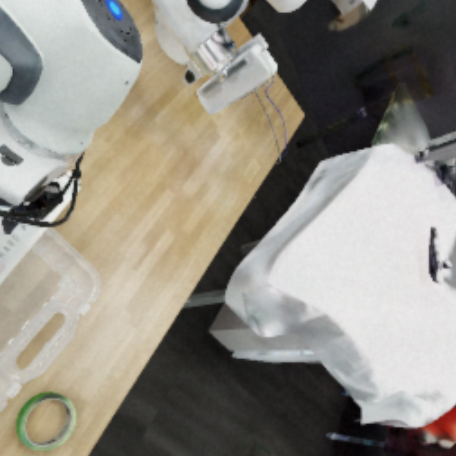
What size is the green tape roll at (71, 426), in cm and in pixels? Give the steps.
Actual size ≈ 10.1 cm
Edge pixels: (26, 402), (64, 440)
Size in the image = √((64 - 26)² + (440 - 402)²) = 54 px
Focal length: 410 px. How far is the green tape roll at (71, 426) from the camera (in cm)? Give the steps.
Depth = focal length × actual size / size in the image = 410 × 10.1 / 54 = 76.7 cm
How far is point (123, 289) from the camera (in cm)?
90.4
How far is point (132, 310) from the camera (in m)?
0.910
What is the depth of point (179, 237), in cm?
102.2
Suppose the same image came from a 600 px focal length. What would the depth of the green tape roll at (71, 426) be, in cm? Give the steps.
Depth = focal length × actual size / size in the image = 600 × 10.1 / 54 = 112.2 cm
